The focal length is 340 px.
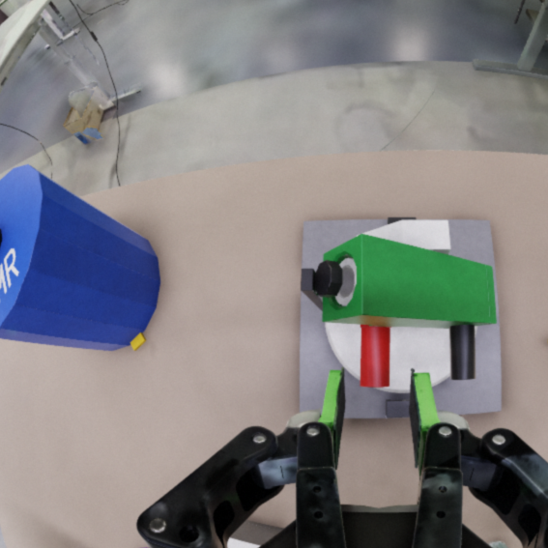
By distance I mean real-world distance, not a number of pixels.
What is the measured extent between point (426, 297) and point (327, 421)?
7.2 cm

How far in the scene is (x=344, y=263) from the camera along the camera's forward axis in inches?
6.02

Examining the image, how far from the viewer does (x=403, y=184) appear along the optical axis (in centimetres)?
30.0

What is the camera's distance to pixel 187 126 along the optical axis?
5.198 feet

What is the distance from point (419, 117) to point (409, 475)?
1430 mm

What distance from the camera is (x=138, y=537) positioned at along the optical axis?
288mm

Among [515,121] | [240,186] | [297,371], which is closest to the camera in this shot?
[297,371]

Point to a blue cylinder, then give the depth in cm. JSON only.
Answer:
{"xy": [59, 258], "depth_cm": 21.5}

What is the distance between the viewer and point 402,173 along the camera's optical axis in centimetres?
30.3

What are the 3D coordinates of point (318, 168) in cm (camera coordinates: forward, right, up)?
(32.7, 4.2, 10.5)

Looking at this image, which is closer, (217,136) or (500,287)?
(500,287)

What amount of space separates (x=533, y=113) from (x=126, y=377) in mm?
1780

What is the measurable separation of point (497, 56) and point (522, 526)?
78.87 inches

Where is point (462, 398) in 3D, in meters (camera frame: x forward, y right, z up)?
(0.229, 0.146, -0.101)

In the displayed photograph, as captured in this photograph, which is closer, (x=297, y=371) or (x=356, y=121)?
(x=297, y=371)

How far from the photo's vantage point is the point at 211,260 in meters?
0.333

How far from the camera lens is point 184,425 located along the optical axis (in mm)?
302

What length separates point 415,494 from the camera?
232 millimetres
